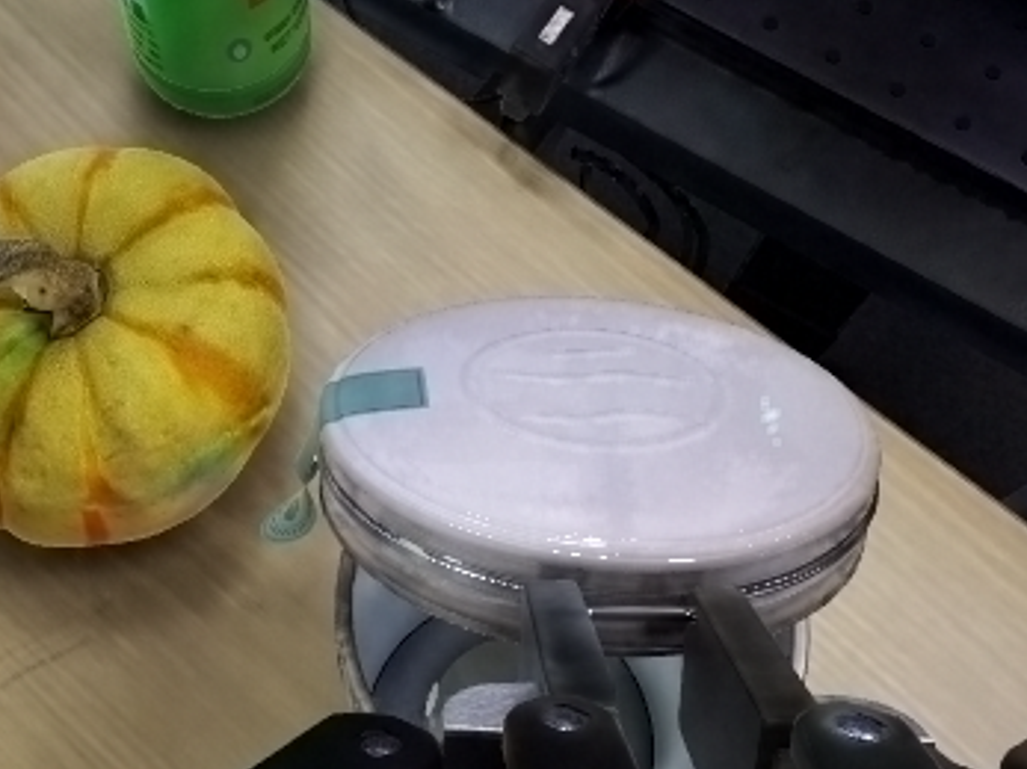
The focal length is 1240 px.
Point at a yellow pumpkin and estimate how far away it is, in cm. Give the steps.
Pixel: (108, 356)
Edges: (78, 147), (78, 547)
Apparent size = 547 - 147 = 400 px
Physical size ~ 12.2 cm
Distance from the camera = focal length * physical size / apparent size = 1240 * 12.2 / 400 = 37.8 cm
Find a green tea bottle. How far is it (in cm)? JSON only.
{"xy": [232, 25], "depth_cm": 40.9}
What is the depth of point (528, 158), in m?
0.453
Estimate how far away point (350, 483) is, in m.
0.192
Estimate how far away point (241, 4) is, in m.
0.402
